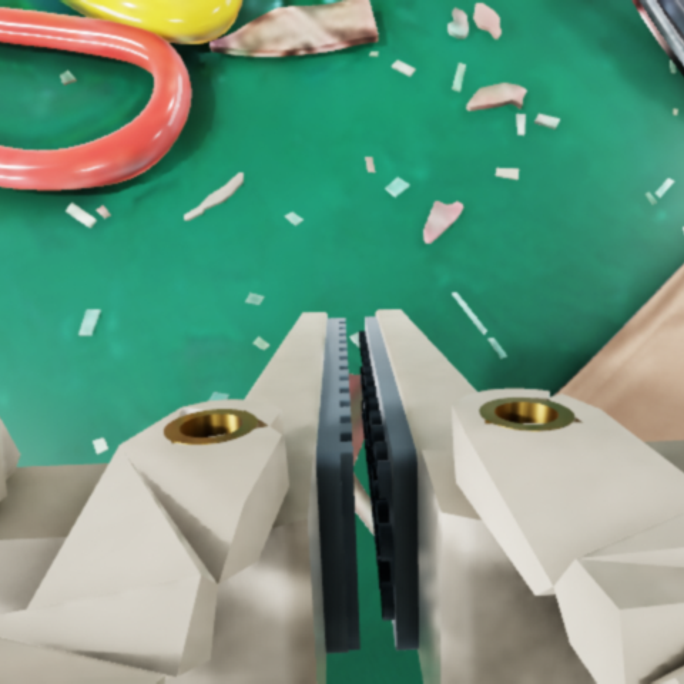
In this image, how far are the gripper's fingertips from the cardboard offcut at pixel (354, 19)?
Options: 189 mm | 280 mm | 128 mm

128 mm

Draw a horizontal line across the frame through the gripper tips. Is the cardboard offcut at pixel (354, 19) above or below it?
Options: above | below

above

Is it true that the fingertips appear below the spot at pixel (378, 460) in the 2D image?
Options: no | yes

no

